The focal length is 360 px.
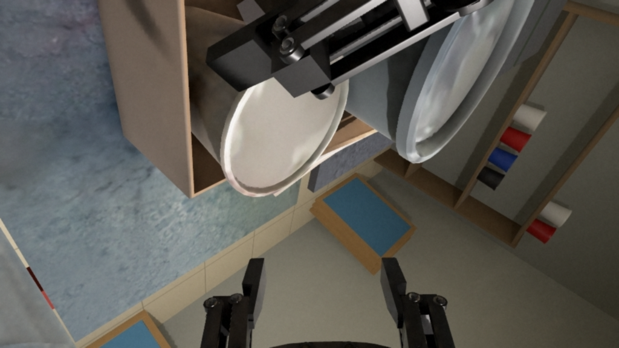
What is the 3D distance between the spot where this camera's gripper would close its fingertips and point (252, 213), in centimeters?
41.6

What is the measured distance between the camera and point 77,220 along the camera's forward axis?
0.346 metres

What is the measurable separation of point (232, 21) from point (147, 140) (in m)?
0.120

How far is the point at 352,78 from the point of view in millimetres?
287

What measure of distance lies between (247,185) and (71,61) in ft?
0.532

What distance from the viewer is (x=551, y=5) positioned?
4.793 feet

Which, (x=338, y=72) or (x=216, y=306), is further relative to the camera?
(x=216, y=306)

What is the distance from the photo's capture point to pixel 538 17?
1.402 meters

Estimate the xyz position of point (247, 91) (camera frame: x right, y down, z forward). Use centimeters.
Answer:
(-3.6, -4.8, 20.8)

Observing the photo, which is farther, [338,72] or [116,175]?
[116,175]

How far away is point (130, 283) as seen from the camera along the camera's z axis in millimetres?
451

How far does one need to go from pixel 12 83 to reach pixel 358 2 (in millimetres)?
276

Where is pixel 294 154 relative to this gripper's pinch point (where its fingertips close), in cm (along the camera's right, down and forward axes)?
(-2.0, -6.6, 11.4)

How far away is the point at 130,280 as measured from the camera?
0.448 m

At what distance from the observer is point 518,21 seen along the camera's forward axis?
0.339 metres

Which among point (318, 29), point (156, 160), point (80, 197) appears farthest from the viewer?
point (80, 197)

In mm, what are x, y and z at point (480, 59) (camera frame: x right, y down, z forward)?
(168, -112, 350)

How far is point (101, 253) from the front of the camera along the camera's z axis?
0.390m

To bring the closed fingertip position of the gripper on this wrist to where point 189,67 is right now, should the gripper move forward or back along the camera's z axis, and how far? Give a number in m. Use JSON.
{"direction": "forward", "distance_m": 0.067}

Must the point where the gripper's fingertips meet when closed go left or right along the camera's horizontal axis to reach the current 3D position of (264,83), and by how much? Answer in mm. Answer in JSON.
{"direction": "left", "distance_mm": 35}

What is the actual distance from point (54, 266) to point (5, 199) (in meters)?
0.099

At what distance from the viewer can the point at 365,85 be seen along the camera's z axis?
281mm

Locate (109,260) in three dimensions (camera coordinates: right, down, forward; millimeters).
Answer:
(-226, 98, 404)

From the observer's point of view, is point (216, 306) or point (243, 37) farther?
point (216, 306)

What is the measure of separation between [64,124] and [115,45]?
0.263ft

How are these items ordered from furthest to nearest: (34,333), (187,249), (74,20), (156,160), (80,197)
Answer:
(187,249), (80,197), (156,160), (74,20), (34,333)

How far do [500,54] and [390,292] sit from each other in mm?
311
